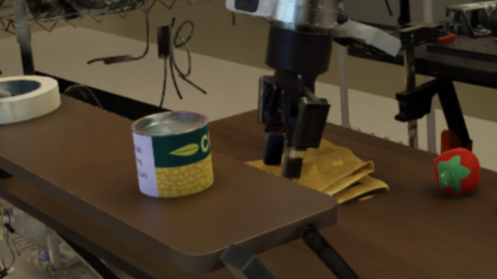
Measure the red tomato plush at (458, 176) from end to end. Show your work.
Physical span ≈ 5.1 cm
Edge pixels: (453, 148), (461, 194)
Span in the image = √((461 − 453)² + (194 − 148)²) = 47 px
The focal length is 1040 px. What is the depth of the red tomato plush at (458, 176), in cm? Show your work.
Depth = focal length × physical span / span in the image = 1040 × 5.1 / 47 = 112.9 cm
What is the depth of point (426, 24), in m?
1.72
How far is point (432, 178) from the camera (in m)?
1.23
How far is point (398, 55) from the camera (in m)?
1.56
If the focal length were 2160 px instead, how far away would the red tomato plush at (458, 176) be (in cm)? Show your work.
Depth = focal length × physical span / span in the image = 2160 × 5.1 / 47 = 234.4 cm
